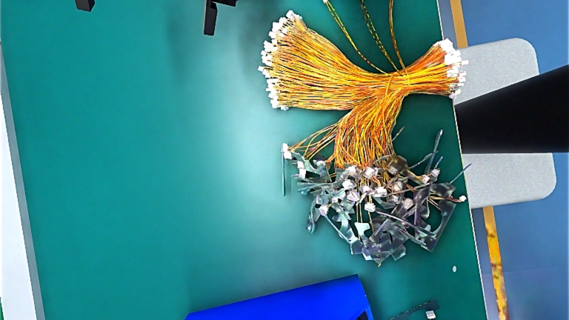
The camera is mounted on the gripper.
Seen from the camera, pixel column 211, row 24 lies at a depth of 8 inches.
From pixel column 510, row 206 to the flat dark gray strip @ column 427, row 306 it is 41 inches.
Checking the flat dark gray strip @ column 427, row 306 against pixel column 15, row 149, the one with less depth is the flat dark gray strip @ column 427, row 306.
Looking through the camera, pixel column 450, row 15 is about 40 inches away.
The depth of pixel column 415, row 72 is 9 inches.
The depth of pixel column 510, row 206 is 40 inches.
